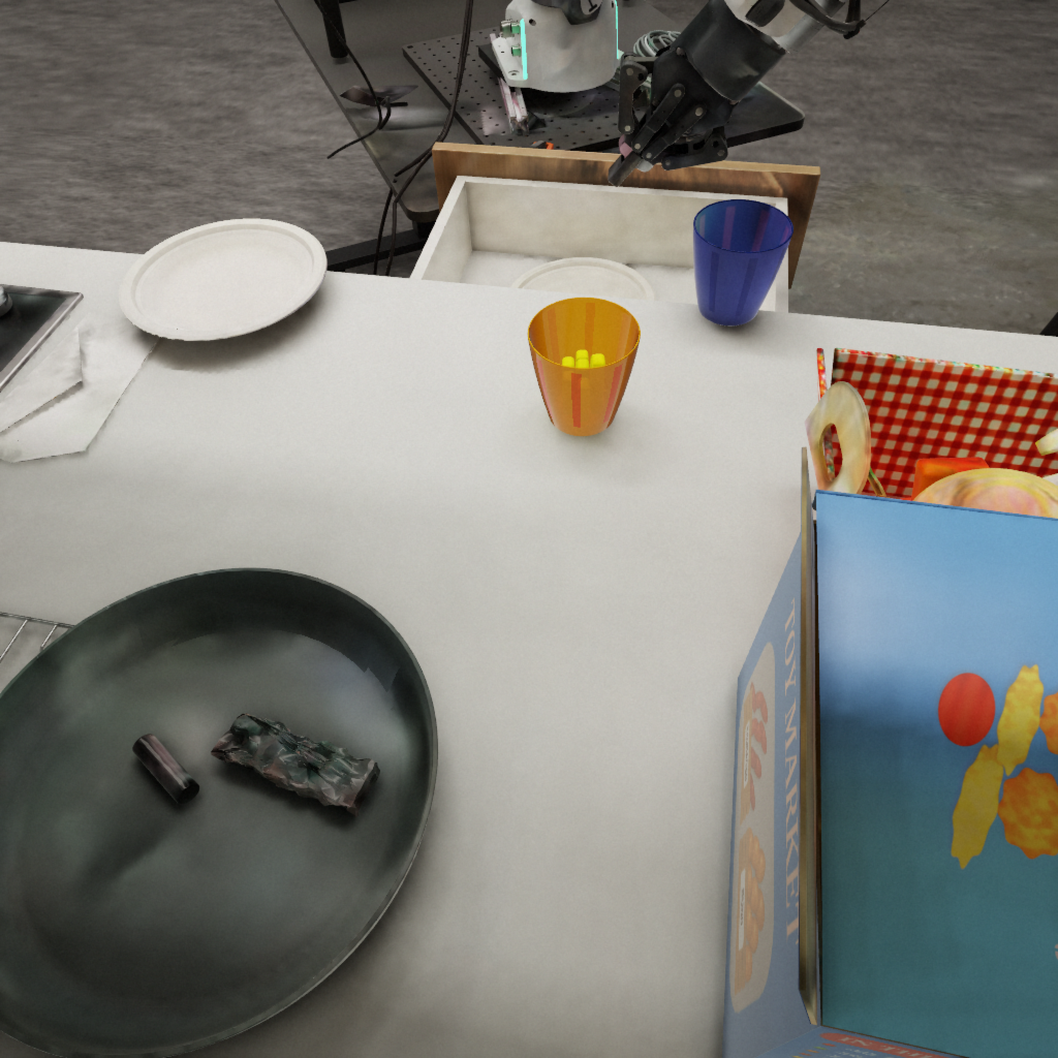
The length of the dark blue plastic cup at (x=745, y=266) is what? around 100 millimetres
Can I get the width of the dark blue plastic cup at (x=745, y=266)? It measures about 69 millimetres.
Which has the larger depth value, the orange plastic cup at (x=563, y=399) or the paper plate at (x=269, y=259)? The paper plate.
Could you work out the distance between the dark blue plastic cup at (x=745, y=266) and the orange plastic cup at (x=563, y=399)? 189 millimetres or so.
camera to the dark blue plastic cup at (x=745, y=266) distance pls About 629 millimetres from the camera.
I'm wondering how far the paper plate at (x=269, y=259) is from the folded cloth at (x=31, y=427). I get 254 millimetres.
